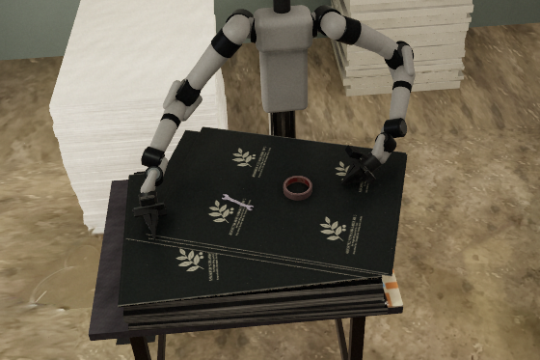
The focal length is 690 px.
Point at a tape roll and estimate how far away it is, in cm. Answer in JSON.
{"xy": [303, 179], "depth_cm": 231.0}
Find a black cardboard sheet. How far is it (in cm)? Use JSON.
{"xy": [216, 170], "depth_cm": 238.7}
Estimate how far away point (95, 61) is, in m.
3.216
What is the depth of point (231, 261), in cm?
207.0
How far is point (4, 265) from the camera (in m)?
3.248
